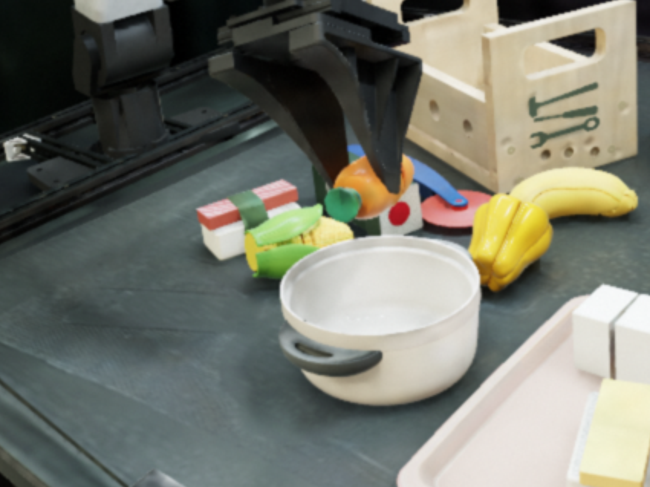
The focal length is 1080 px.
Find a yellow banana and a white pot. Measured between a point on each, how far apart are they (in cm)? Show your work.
Yellow banana: at (595, 199), depth ≈ 76.5 cm
White pot: at (413, 302), depth ≈ 69.1 cm
Offset across the image ≈ 15.7 cm
Depth offset = 76.5 − 69.1 = 7.4 cm
Total distance = √(offset across the image² + depth offset²) = √(15.7² + 7.4²) = 17.4 cm
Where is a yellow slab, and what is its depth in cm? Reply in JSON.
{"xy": [604, 460], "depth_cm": 49.4}
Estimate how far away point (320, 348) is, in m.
0.596
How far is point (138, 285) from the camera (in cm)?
79.2
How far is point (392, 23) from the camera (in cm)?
62.2
